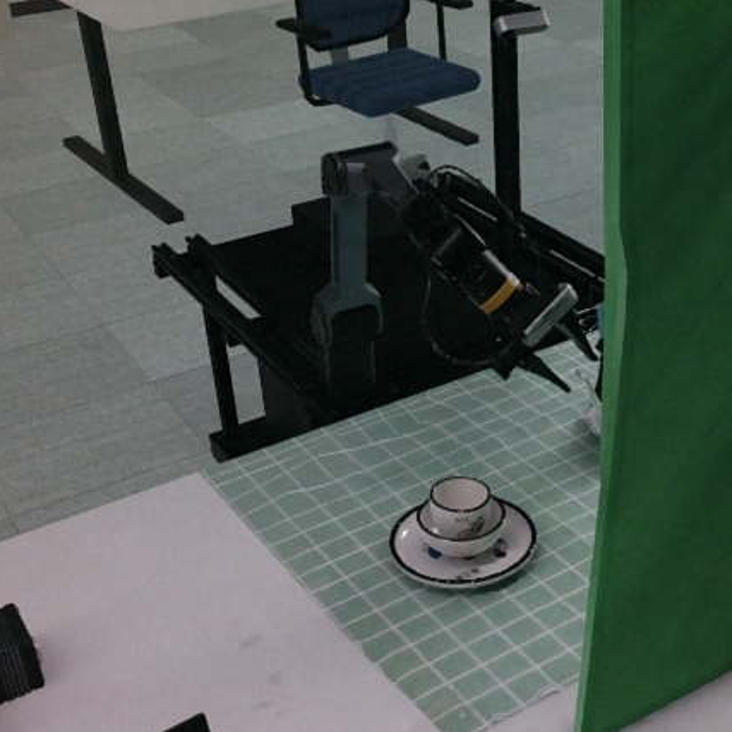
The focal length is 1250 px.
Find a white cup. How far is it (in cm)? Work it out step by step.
Location: (453, 501)
Endpoints: (430, 507), (490, 507)
Size in pixels = 490 - 430 = 60 px
True size ≈ 7.4 cm
Distance = focal length × true size / size in pixels = 1250 × 7.4 / 60 = 154.2 cm
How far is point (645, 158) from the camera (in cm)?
102.5
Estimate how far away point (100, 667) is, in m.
1.427
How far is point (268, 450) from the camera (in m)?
1.815
